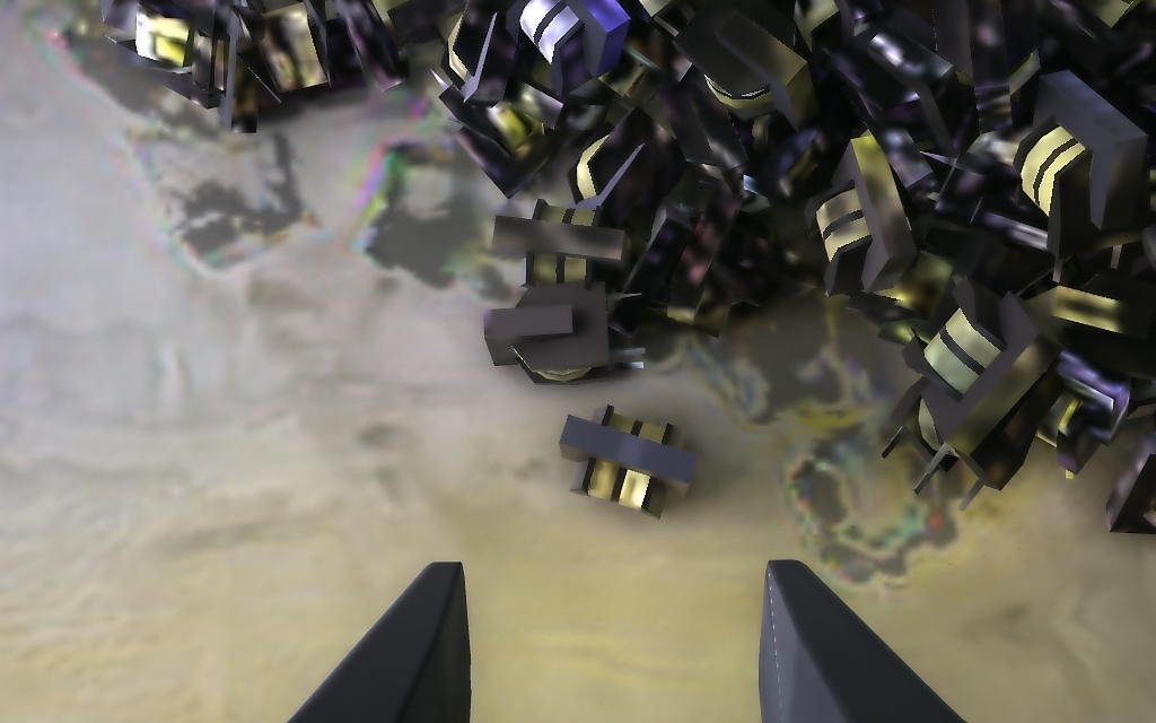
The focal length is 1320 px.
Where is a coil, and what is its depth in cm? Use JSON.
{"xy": [605, 450], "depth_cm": 14.7}
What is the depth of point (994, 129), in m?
0.147
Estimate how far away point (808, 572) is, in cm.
10.9
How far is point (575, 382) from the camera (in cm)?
16.4
